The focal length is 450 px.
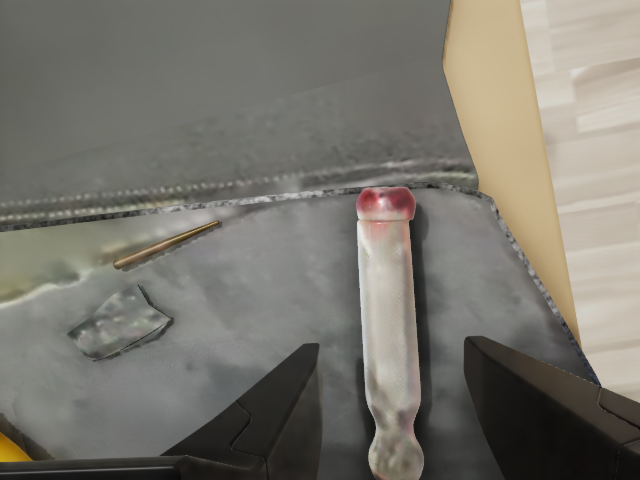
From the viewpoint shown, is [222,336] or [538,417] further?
[222,336]

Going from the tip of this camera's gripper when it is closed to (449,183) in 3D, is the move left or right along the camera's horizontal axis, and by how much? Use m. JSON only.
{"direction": "right", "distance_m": 0.020}

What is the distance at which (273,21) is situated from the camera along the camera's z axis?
0.423 feet

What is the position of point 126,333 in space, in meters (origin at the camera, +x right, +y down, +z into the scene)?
(-0.059, 0.028, 0.136)

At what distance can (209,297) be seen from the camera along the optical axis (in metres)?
0.136

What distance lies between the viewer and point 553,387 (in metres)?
0.073

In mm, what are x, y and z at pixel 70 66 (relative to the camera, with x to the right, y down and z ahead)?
(-74, -52, 133)

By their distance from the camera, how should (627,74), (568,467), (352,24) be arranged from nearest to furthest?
(568,467), (352,24), (627,74)

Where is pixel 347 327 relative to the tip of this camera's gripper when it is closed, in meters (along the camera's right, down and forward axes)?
(-0.009, -0.003, 0.025)

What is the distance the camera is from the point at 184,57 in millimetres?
131

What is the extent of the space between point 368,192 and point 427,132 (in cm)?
3.0

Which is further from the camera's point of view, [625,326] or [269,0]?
[625,326]

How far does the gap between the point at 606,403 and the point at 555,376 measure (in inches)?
0.45

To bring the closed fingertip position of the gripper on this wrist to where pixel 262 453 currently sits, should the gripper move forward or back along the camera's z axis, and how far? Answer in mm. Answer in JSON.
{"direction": "back", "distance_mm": 51}

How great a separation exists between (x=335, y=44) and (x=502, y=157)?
0.059m

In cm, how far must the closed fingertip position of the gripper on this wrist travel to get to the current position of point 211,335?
5.8

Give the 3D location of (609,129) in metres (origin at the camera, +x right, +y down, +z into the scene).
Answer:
(0.263, -0.100, 0.407)

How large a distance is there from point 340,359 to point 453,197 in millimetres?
58

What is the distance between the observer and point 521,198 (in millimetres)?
133

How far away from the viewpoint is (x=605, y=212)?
413 mm

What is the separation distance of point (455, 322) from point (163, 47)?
11.8 centimetres

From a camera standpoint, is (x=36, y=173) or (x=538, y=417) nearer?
(x=538, y=417)

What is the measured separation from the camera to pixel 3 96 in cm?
13.5

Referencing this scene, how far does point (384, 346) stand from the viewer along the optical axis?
118 mm

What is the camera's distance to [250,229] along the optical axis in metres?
0.132

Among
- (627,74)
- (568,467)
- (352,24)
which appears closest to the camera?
(568,467)

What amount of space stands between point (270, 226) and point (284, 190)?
12 mm
